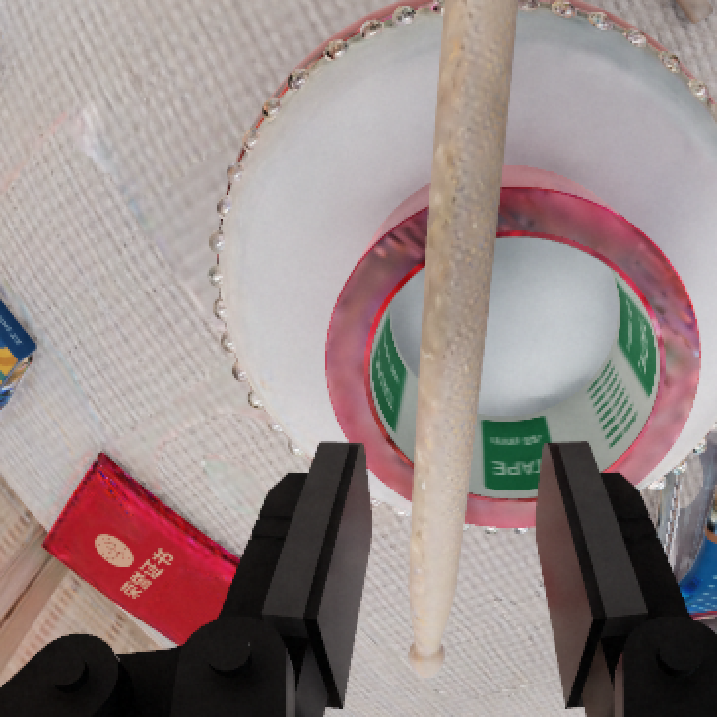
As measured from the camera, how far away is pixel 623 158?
16.4cm

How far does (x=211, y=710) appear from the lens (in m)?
0.05

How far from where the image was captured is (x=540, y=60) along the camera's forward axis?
15.5cm

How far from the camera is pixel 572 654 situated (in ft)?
0.21

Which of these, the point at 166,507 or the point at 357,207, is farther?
the point at 166,507

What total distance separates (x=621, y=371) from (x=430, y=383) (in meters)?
0.08

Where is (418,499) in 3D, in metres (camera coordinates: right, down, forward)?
(0.016, 0.039, 0.155)

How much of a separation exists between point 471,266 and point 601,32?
0.10 metres

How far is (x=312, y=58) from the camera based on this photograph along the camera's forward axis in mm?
186

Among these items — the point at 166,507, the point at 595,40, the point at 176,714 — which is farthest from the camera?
the point at 166,507

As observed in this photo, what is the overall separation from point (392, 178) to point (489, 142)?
0.07 metres

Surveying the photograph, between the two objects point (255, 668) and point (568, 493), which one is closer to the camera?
point (255, 668)

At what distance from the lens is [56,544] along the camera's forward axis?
1.560ft

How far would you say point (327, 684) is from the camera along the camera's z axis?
0.222 feet

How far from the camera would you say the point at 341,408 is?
0.16 meters

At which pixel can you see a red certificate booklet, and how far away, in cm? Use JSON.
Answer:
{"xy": [184, 570], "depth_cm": 45.4}

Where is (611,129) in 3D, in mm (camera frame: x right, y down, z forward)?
(78, -73, 160)

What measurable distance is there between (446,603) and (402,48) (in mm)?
175
